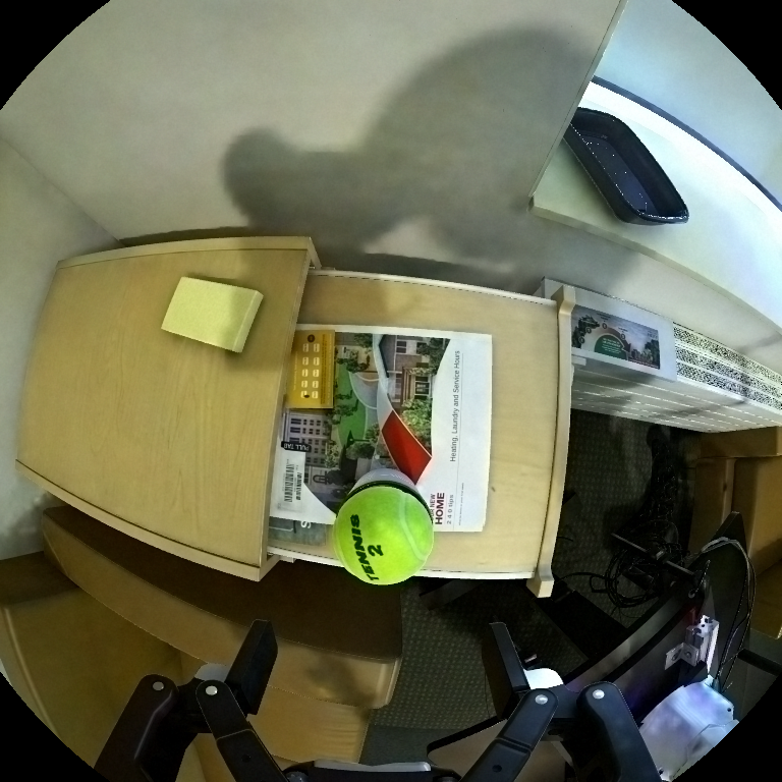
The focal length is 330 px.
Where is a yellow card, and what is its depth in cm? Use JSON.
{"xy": [304, 380], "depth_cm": 36.1}
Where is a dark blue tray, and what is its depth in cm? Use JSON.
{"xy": [641, 179], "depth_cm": 32.6}
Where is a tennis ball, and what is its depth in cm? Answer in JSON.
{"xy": [383, 528], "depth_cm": 17.6}
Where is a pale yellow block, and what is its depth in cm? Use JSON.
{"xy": [228, 306], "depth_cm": 32.2}
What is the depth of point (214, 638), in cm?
31.6
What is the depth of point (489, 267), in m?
0.504
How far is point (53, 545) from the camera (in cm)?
32.8
